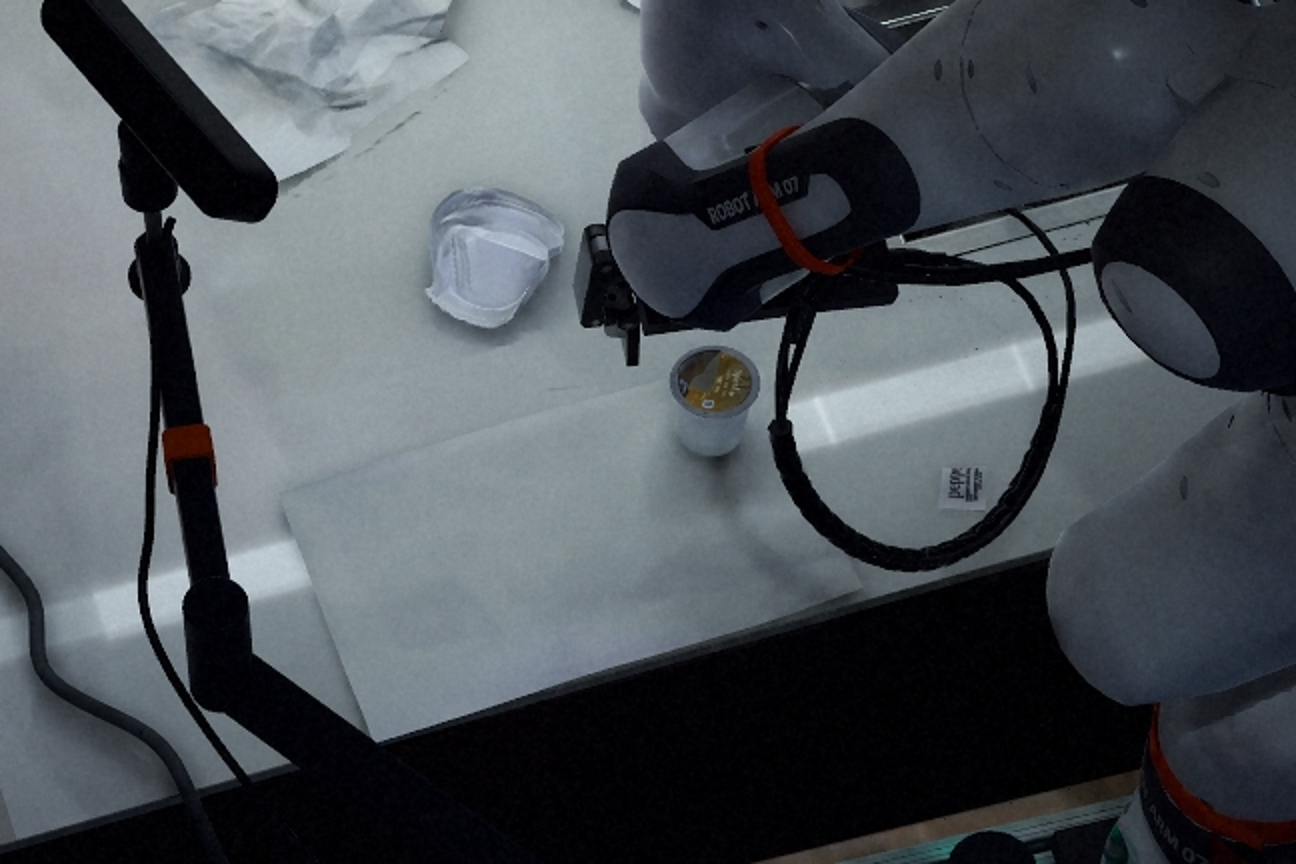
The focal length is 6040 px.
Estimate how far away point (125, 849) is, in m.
3.279
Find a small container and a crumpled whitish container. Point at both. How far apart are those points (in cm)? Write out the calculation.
Small container: pixel (715, 419), depth ≈ 330.6 cm
Crumpled whitish container: pixel (509, 243), depth ≈ 341.1 cm
Difference in the image plane ≈ 15.1 cm
Depth difference = 341.1 − 330.6 = 10.5 cm
Distance = √(difference in the image plane² + depth difference²) = √(15.1² + 10.5²) = 18.4 cm
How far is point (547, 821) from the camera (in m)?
3.400
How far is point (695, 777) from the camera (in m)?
3.413
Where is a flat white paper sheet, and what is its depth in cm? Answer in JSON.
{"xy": [477, 535], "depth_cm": 331.8}
